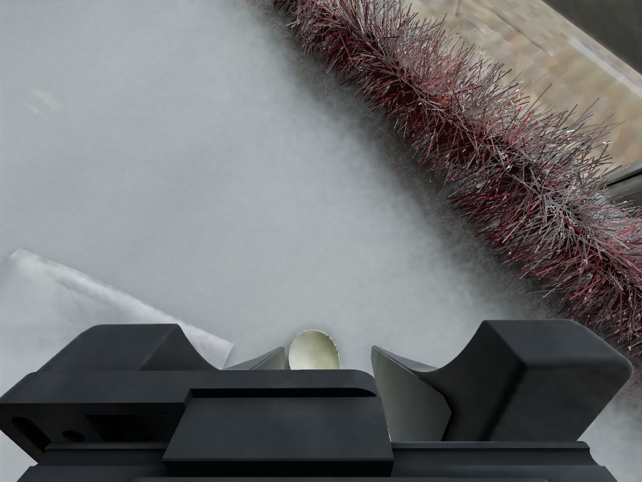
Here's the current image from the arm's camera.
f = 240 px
i need the depth for point (34, 256)
Measure in cm.
18.3 centimeters.
In this photo, does point (5, 83) lie less than 10 centimeters from the point the shot was taken from? True or false?
False.
How far away from the viewer does point (79, 66) sit, in cm?
22.8 centimeters.
What is the direct line distance between point (272, 178) and point (310, 296), in cm?
10.7 centimeters.
How far is point (310, 296) from me, looking through this camera, in cm?
18.6 centimeters.
what is distance between point (79, 66) and point (41, 120)
Measure in cm.
6.4 centimeters.
